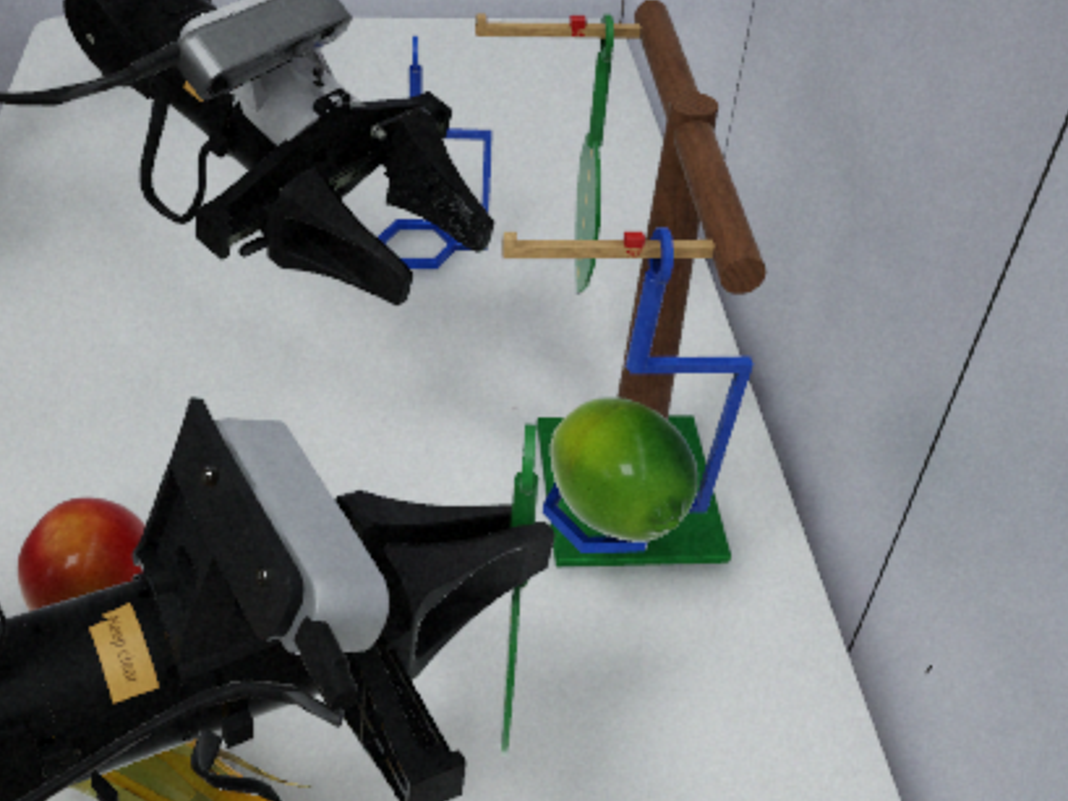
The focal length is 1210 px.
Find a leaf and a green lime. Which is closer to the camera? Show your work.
Leaf: at (588, 212), depth ≈ 74.7 cm
Green lime: at (625, 452), depth ≈ 58.9 cm
Compare the depths: 58.9 < 74.7
Closer: green lime
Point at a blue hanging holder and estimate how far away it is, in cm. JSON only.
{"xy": [659, 267], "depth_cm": 53.8}
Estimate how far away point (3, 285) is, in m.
0.913
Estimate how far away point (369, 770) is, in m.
0.636
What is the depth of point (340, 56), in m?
1.201
